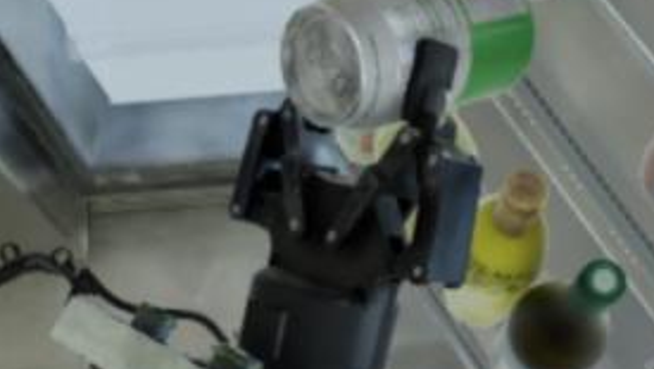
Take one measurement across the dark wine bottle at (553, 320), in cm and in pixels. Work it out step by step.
Actual span ≈ 7.0 cm
Edges: (525, 292), (596, 363)
Span in pixels = √((596 − 525)² + (363 − 292)²) = 100 px
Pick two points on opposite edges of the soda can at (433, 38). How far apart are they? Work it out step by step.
Actual span ≈ 12.6 cm
Edges: (283, 76), (532, 14)
Span in pixels = √((532 − 283)² + (76 − 14)²) = 257 px
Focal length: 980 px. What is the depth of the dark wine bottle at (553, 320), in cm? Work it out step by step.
Depth = focal length × actual span / span in pixels = 980 × 7.0 / 100 = 68.6 cm
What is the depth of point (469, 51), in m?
0.452
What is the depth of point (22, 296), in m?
1.533
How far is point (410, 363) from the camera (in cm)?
150.0
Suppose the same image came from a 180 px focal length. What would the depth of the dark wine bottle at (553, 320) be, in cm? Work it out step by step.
Depth = focal length × actual span / span in pixels = 180 × 7.0 / 100 = 12.6 cm
